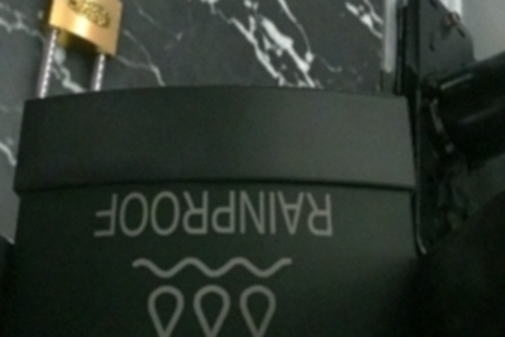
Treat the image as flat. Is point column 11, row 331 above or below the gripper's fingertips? below
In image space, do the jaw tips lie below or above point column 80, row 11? below
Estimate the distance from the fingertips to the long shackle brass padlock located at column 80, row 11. ~180 mm
